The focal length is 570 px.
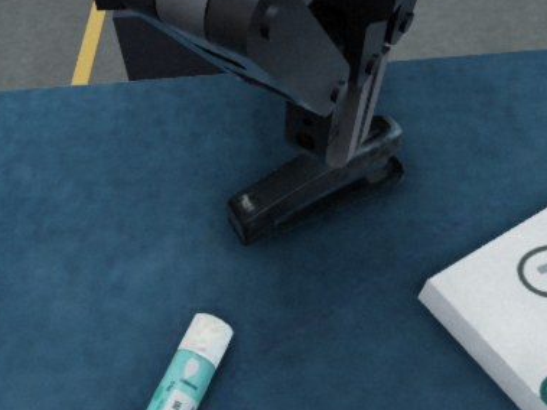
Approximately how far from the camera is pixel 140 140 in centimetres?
41.4

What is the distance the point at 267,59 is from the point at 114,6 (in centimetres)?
46.0

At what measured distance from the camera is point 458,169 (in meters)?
0.401

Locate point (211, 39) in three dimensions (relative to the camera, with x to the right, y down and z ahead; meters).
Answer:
(-0.010, -0.024, 0.087)

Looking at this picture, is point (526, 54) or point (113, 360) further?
point (526, 54)

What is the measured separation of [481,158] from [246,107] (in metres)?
0.165

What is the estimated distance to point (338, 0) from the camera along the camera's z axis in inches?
5.06

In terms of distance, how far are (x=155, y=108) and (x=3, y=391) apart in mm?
233

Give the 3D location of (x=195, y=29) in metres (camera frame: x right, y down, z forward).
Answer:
(-0.013, -0.026, 0.087)

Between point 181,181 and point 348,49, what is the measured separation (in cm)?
26.9

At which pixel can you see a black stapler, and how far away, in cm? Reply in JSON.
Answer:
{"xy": [325, 186], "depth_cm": 35.1}

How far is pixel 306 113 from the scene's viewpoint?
162 mm

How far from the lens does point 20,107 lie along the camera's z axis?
43.4 centimetres

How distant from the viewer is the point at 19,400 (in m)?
0.298

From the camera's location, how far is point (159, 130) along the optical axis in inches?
16.52

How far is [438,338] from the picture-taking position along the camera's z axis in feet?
1.082
